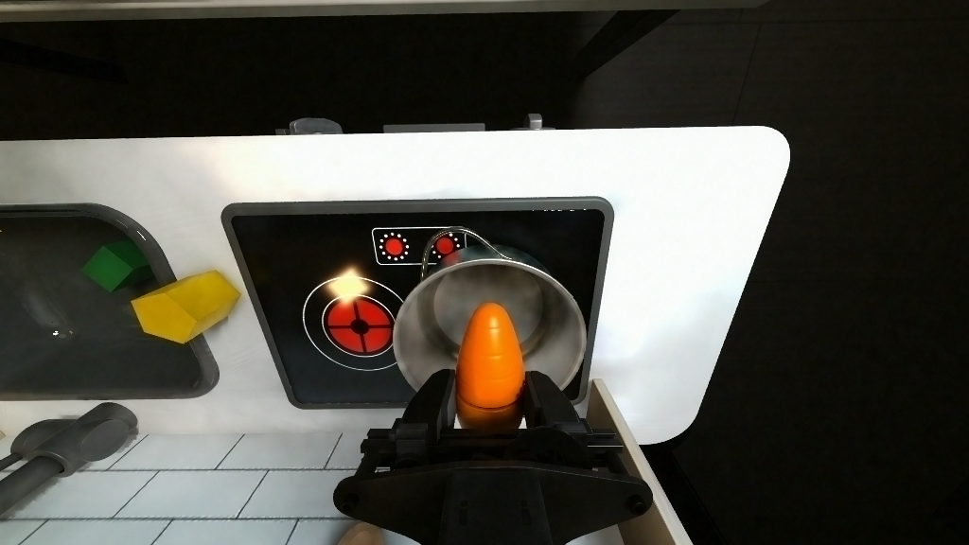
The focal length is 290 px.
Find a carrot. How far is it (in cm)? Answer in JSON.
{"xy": [499, 360], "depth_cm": 13.3}
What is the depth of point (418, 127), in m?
0.335
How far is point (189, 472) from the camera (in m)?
0.258
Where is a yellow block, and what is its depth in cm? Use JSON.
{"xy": [178, 319], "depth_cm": 19.3}
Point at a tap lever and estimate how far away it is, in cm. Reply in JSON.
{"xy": [13, 457], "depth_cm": 24.0}
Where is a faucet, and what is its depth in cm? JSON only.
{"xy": [111, 435], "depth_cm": 26.1}
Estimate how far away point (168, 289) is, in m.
0.194
